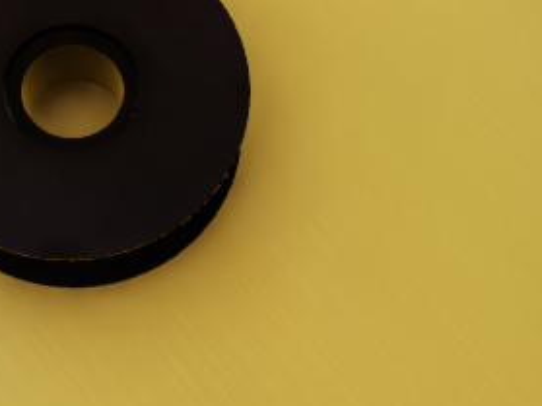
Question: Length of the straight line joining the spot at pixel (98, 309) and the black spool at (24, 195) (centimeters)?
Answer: 9.2 centimeters

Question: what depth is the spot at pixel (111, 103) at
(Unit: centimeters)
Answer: 79.3 centimeters

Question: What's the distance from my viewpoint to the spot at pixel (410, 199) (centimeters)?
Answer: 79.4 centimeters

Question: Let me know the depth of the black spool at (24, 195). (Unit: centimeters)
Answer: 70.0 centimeters

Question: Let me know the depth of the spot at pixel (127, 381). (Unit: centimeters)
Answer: 74.5 centimeters

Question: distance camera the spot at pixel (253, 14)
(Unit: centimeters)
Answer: 81.9 centimeters

